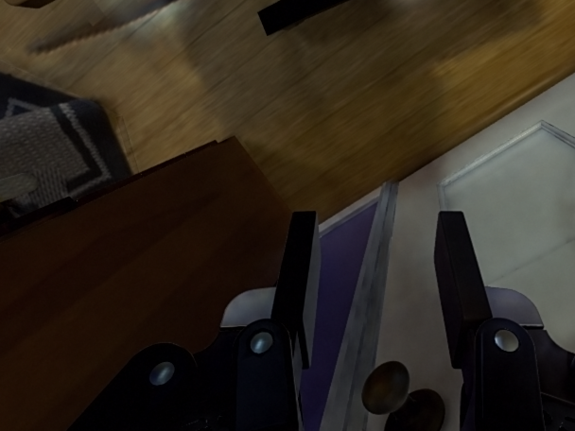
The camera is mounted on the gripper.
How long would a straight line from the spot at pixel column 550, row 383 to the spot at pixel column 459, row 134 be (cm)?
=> 117.7 cm
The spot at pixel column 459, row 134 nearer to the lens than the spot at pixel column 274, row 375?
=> no
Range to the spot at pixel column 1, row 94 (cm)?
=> 150.1 cm
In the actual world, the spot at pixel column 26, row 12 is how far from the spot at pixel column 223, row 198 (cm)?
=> 90.2 cm
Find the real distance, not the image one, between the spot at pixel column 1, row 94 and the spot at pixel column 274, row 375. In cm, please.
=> 172.8 cm
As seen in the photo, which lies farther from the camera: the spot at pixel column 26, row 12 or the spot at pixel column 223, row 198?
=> the spot at pixel column 26, row 12
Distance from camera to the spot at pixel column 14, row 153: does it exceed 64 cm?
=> yes
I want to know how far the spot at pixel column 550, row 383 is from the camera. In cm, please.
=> 8.0 cm
